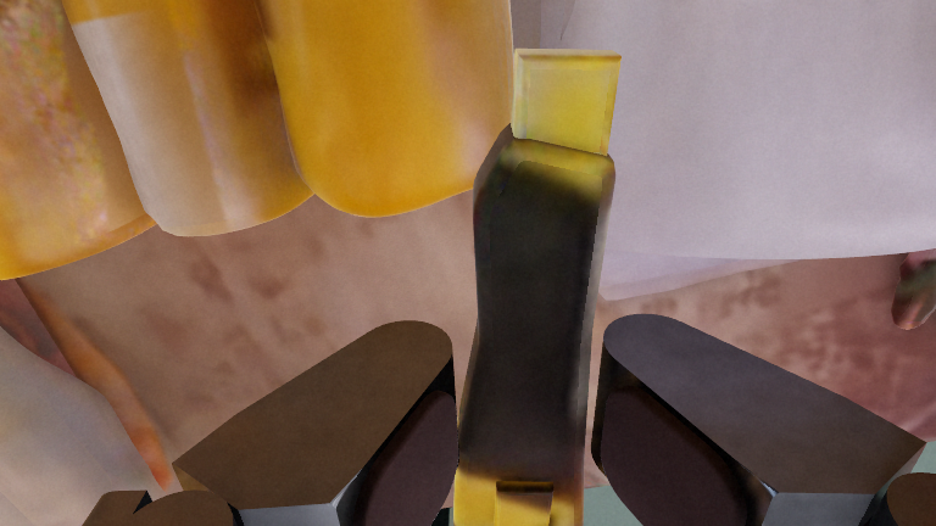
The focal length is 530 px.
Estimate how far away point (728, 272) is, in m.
0.334
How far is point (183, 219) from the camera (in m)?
0.224
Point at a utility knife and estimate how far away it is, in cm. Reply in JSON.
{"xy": [560, 169], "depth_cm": 9.2}
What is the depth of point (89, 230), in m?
0.233
